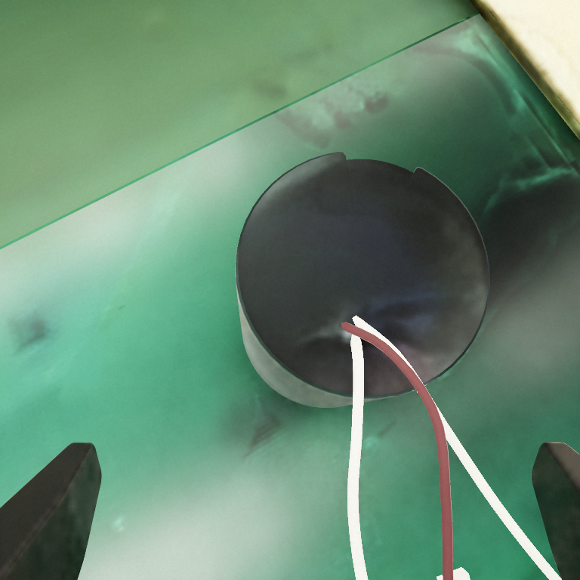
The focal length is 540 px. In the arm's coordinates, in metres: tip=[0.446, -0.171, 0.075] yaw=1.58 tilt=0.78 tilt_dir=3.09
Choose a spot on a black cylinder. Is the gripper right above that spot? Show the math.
Black cylinder: at (369, 273)
Where the gripper would land: (282, 437)
Offset right in the image ≈ 0.020 m
Offset up in the image ≈ 0.050 m
Image right, in the arm's axes = (cos(yaw), sin(yaw)) = (cos(1.58), sin(1.58)) = (-0.009, 1.000)
Image up, in the arm's axes = (-sin(yaw), cos(yaw)) = (-1.000, -0.009)
Move = offset right × image right + offset up × image up = 0.020 × (-0.009, 1.000) + 0.050 × (-1.000, -0.009) = (-0.050, 0.020) m
New position = tip + move = (0.446, -0.171) + (-0.050, 0.020) = (0.396, -0.151) m
Length of the move = √((-0.050)² + 0.020²) = 0.054 m
Lined up (within 0.02 m)? 0.054 ≥ 0.02, so no
